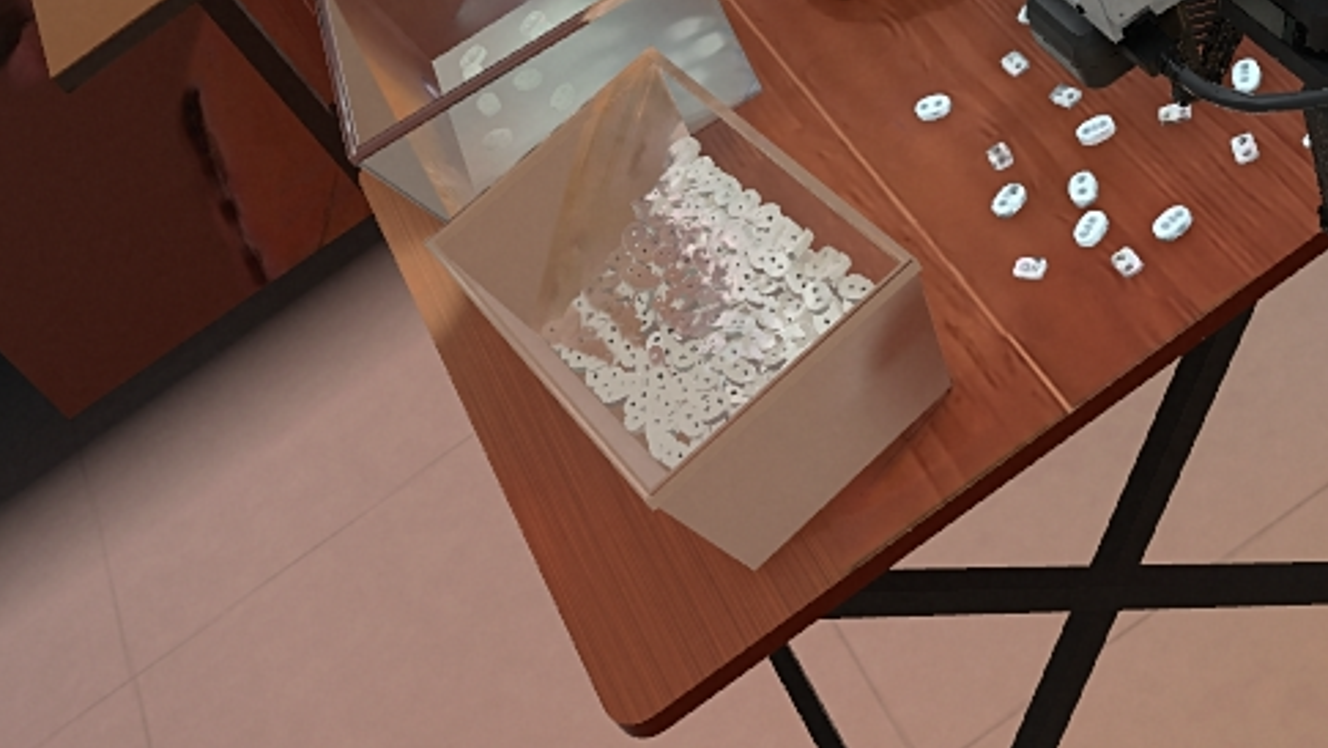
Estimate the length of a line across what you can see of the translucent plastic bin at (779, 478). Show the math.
Physical size ≈ 18.8 cm
Opposite edges: (574, 418), (834, 194)
Size in the image = √((834 - 574)² + (418 - 194)²) = 343 px
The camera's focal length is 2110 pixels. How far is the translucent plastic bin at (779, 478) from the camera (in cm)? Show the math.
Distance from the camera = focal length × physical size / size in the image = 2110 × 18.8 / 343 = 115.7 cm
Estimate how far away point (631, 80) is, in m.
1.324
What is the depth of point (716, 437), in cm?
108.4
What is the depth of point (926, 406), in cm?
117.6
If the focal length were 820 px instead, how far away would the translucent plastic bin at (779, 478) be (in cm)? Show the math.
Distance from the camera = focal length × physical size / size in the image = 820 × 18.8 / 343 = 44.9 cm
